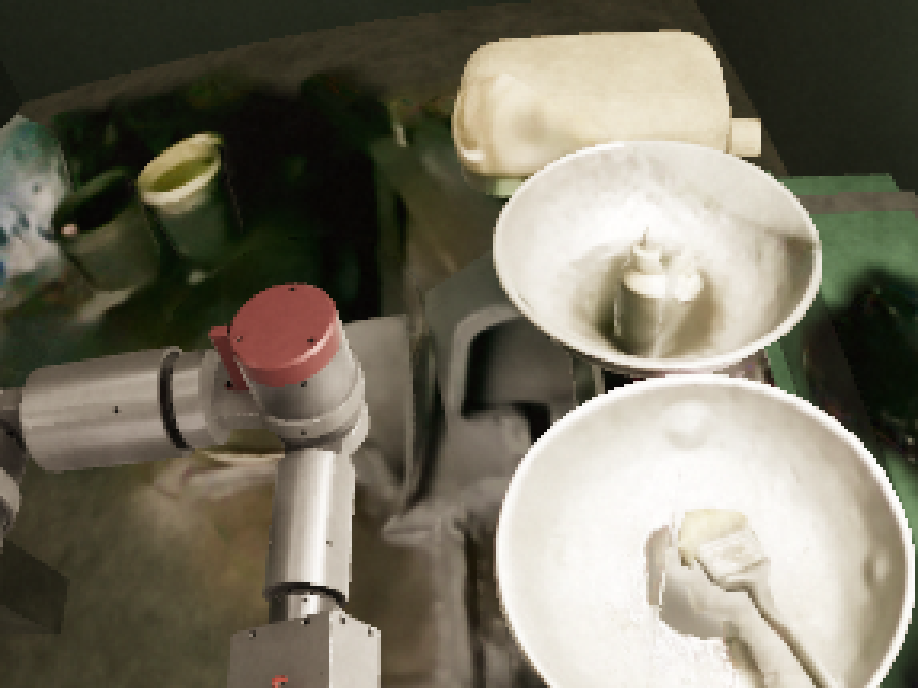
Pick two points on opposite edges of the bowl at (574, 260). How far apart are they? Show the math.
Actual size: about 31.9 cm
Edge pixels: (492, 259), (822, 259)
Size in pixels = 822 - 492 = 330 px
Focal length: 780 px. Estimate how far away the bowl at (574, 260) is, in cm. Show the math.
Distance = focal length * actual size / size in pixels = 780 * 31.9 / 330 = 75.4 cm
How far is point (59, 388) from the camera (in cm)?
43.4
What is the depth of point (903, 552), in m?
0.53
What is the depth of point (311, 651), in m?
0.38
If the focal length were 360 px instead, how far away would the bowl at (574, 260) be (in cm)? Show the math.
Distance = focal length * actual size / size in pixels = 360 * 31.9 / 330 = 34.8 cm
